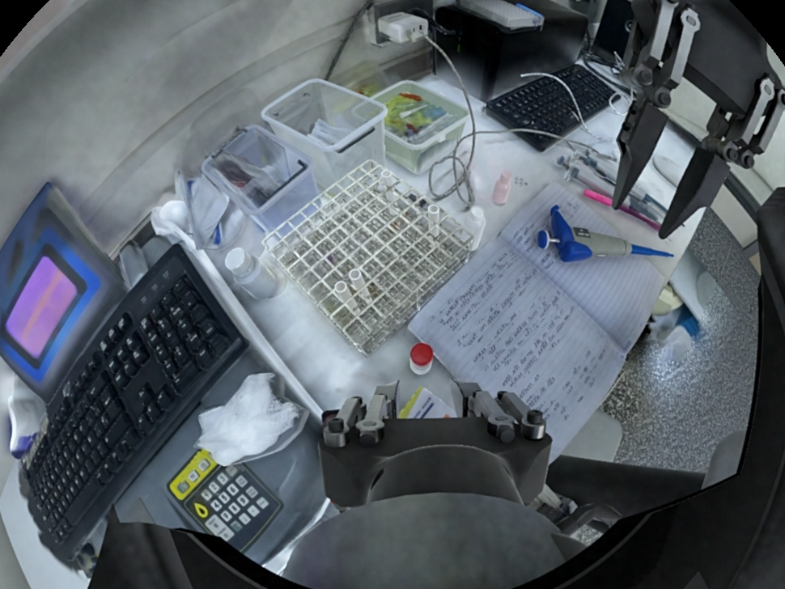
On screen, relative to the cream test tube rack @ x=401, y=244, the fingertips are lower.
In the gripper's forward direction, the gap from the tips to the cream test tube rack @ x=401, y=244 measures 7.4 inches.
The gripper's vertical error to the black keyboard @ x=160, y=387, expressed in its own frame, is 0.8 inches down.
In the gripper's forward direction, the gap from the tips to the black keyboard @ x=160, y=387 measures 0.7 inches.
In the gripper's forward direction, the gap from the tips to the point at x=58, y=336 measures 0.5 inches.
